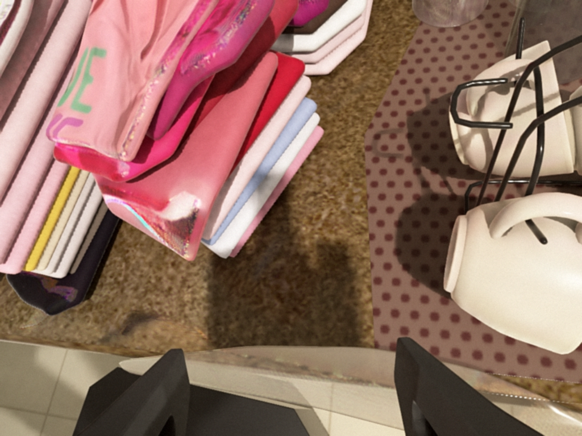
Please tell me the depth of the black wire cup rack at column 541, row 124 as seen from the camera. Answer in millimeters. The depth is 180 mm.
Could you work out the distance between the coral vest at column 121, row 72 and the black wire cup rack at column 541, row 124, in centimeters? That's roughly 21.9 cm.
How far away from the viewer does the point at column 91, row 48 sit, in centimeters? About 28.3 cm from the camera.
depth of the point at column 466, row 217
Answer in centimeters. Around 23.0 cm.
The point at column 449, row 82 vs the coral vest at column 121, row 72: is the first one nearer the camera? No.
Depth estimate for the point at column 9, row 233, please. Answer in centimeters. The camera is 30.7 cm from the point at column 9, row 233.
